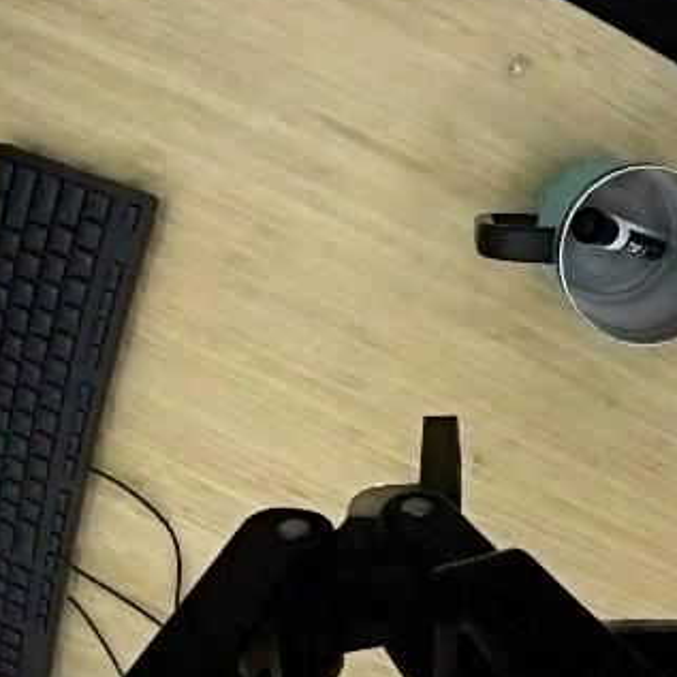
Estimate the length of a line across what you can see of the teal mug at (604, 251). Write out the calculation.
Actual size ≈ 8.1 cm
Edge pixels: (570, 303), (663, 164)
Size in the image = sqrt((663 - 570)^2 + (303 - 164)^2) = 167 px
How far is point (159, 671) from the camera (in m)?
0.083
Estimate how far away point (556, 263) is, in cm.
38.0
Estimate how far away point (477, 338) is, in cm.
50.1
